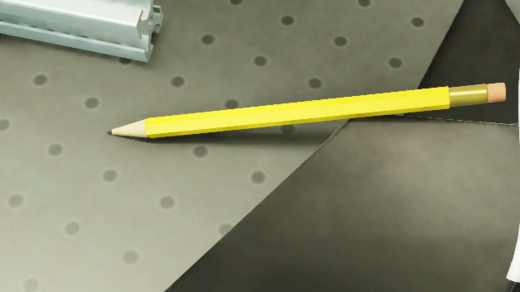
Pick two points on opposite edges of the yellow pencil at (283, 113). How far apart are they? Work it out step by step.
True size ≈ 14.9 cm
Edge pixels: (106, 131), (505, 91)
Apparent size = √((505 − 106)² + (131 − 91)²) = 401 px
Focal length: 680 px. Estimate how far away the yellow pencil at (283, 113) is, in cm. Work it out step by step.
Depth = focal length × true size ÷ apparent size = 680 × 14.9 ÷ 401 = 25.3 cm
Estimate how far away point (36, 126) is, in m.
0.270
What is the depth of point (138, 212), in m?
0.254
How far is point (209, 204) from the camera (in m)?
0.255
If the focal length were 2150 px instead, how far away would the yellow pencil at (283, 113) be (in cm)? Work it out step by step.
Depth = focal length × true size ÷ apparent size = 2150 × 14.9 ÷ 401 = 79.9 cm
